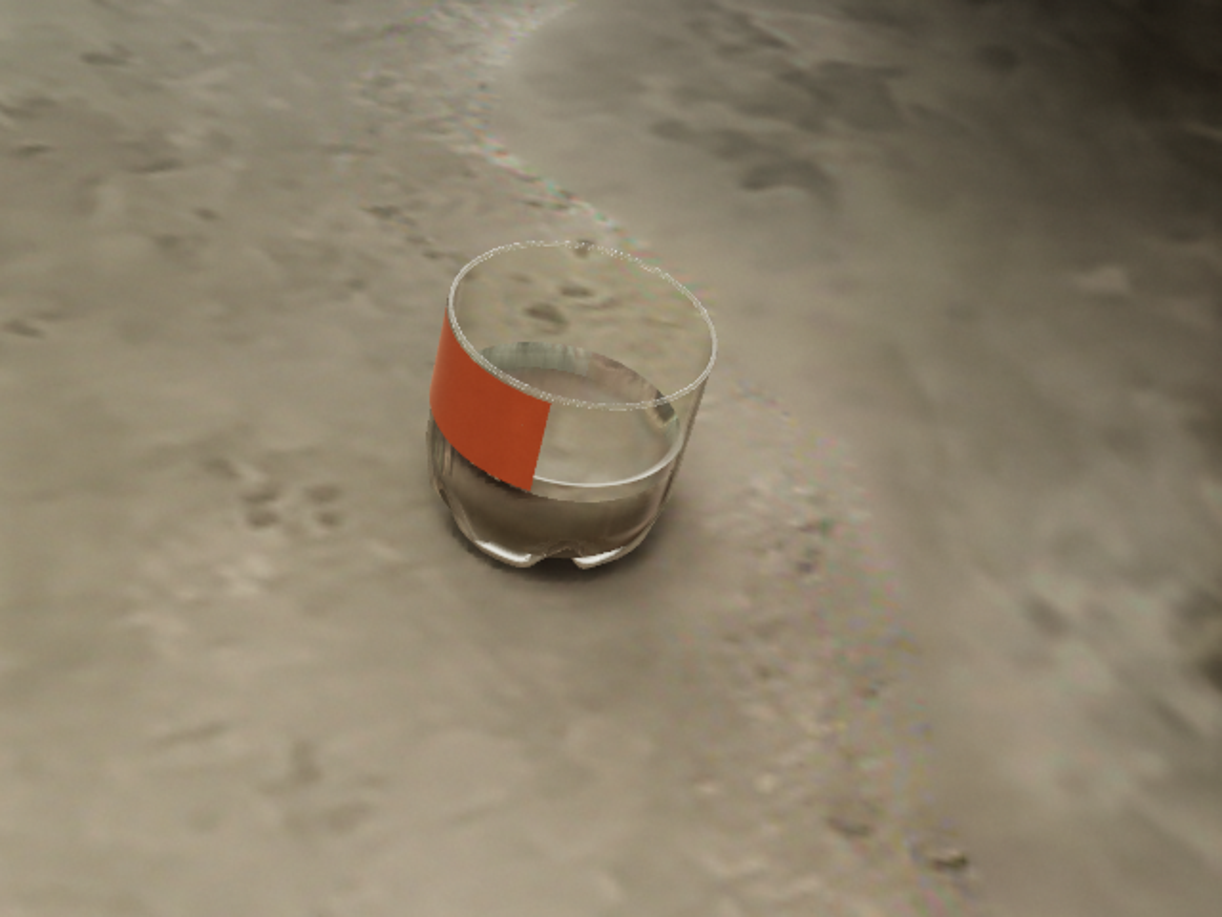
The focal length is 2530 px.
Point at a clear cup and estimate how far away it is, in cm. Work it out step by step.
Pixel: (606, 430)
Edges: (505, 563), (607, 248)
Span in pixels = sqrt((607 - 505)^2 + (563 - 248)^2) = 331 px
Physical span: about 7.5 cm
Depth = focal length * physical span / span in pixels = 2530 * 7.5 / 331 = 57.3 cm
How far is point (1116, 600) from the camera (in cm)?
59.7
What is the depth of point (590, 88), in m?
0.73
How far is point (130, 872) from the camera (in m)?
0.47
